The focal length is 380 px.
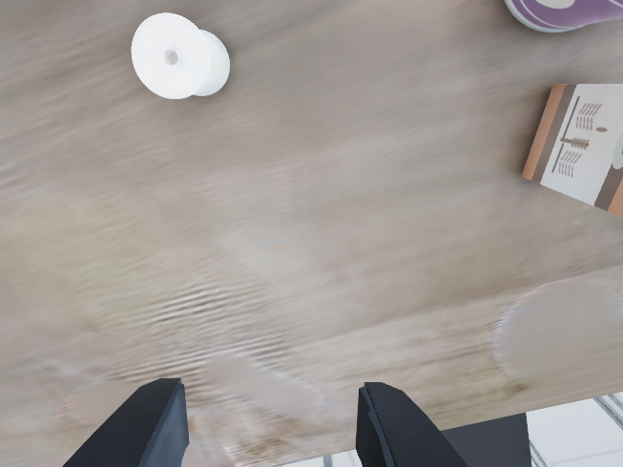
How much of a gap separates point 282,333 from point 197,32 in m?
0.178

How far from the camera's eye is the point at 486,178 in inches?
8.36

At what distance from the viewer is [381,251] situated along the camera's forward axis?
226 millimetres

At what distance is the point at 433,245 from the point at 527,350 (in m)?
0.105

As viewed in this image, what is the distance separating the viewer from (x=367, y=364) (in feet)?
0.844

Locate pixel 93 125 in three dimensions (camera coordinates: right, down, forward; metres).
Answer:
(-0.115, -0.057, 0.191)

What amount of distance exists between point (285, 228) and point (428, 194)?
0.271 feet

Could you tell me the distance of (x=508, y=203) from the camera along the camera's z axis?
0.218m

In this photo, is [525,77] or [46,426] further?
[46,426]

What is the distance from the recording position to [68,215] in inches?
8.22

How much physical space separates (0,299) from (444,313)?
0.925 feet

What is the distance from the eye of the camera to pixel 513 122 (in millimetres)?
202

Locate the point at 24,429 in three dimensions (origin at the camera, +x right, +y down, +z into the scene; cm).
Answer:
(-21.5, 14.7, 26.8)

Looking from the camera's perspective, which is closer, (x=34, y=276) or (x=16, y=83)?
(x=16, y=83)

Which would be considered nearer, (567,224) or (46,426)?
(567,224)

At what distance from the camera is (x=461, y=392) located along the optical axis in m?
0.269

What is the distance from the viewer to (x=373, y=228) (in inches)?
8.67

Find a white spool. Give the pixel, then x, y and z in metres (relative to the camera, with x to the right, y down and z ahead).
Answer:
(179, 67), at (-0.050, -0.063, 0.140)
